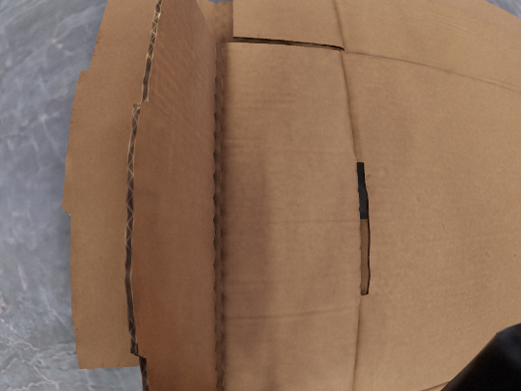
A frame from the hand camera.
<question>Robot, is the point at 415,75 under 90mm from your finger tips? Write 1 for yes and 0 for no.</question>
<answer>0</answer>
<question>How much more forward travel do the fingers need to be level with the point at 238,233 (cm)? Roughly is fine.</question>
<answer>3cm or so.</answer>
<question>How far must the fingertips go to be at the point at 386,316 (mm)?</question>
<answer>My estimate: 80mm.</answer>
